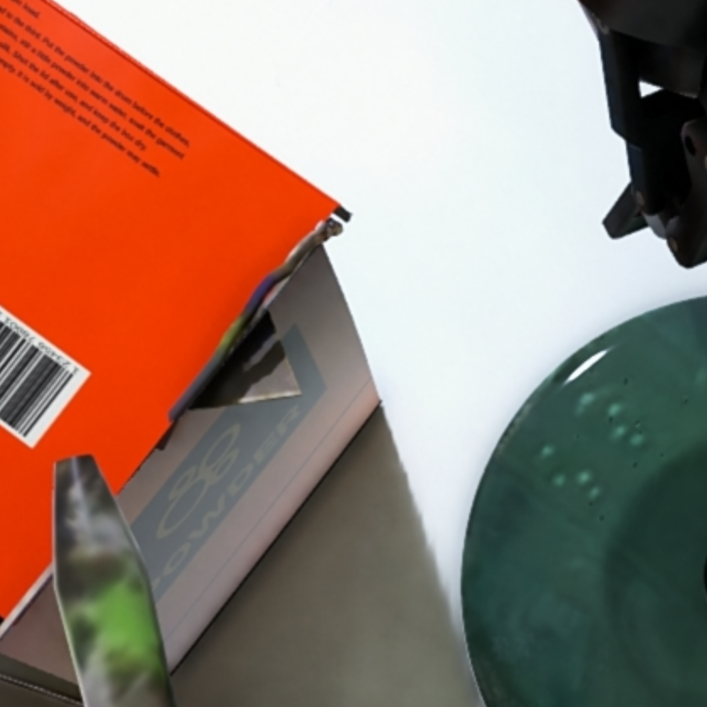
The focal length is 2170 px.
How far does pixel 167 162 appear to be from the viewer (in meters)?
0.666

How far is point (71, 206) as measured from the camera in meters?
0.666

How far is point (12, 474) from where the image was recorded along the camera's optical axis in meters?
0.652

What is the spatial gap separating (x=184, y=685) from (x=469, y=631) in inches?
4.73

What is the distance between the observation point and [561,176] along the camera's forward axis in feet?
3.068

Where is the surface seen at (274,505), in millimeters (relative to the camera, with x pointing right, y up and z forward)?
(-32, -60, 866)

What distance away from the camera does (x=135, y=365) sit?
0.656m

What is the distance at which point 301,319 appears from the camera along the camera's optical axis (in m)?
0.724

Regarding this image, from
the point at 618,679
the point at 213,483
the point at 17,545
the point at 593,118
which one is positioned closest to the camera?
the point at 17,545

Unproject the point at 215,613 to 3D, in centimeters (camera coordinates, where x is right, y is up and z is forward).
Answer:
(-5.7, -10.8, 90.1)

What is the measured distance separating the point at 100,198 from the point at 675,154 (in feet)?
0.583

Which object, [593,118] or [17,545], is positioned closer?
[17,545]

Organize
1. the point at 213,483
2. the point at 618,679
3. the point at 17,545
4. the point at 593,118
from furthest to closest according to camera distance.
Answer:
the point at 593,118 > the point at 618,679 > the point at 213,483 > the point at 17,545

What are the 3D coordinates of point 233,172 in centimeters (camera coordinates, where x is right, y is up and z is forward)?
(-3.7, 5.5, 66.4)

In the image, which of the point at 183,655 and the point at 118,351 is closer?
the point at 118,351

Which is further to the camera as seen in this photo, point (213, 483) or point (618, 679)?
point (618, 679)

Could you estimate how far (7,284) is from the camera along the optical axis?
663mm

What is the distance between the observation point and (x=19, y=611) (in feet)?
2.100

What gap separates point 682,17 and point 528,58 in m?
0.410

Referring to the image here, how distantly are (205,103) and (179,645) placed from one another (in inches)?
9.41

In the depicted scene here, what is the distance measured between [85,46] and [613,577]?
0.336m

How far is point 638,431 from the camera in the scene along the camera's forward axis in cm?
89.6

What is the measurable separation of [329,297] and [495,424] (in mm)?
195
